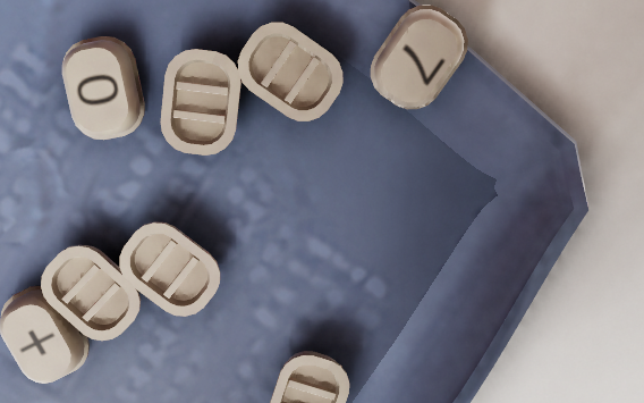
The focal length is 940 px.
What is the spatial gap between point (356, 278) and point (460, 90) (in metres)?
0.025

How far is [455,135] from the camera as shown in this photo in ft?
0.360

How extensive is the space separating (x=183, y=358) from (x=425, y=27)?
4.8 cm

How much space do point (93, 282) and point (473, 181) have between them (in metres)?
0.046

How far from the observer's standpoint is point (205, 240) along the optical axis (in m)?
0.111

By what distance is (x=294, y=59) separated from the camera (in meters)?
0.105

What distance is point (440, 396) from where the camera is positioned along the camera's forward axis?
0.111 m

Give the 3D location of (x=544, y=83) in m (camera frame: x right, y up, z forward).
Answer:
(0.026, 0.014, 0.112)

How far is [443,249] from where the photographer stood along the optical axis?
112mm

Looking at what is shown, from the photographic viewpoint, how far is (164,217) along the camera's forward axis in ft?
0.362

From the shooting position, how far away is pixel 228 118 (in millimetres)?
104

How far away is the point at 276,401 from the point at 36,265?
33 millimetres

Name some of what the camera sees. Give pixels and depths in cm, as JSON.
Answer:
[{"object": "cream button", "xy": [73, 282], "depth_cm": 10.8}]

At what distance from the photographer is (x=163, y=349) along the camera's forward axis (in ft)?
0.371

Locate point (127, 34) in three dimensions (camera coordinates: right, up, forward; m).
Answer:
(-0.022, 0.019, 0.107)
